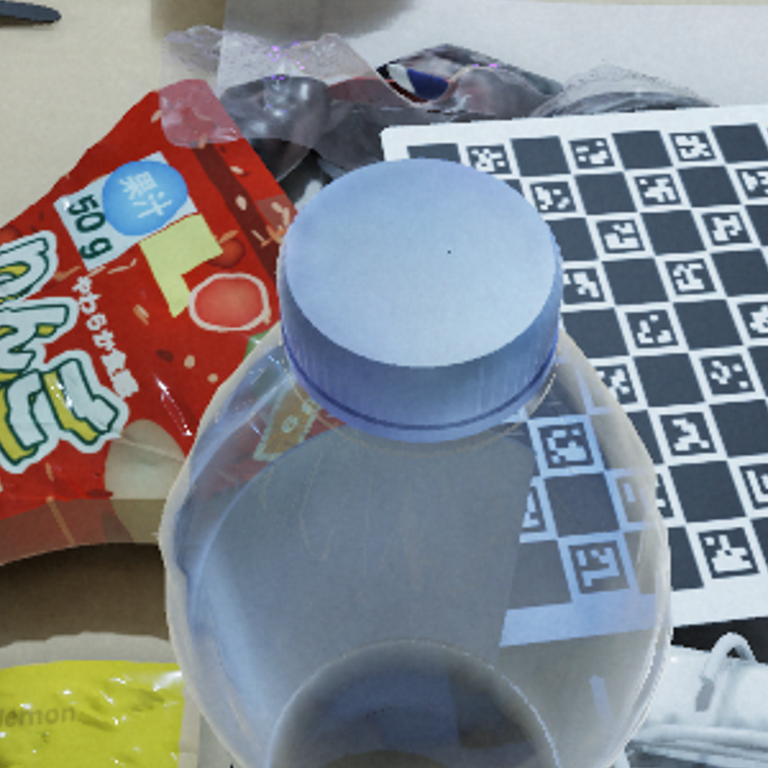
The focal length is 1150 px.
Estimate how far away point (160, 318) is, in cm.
37.2
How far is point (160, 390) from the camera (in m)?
0.359
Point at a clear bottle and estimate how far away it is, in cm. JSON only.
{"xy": [446, 718], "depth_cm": 14.4}
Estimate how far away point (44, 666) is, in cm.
34.6
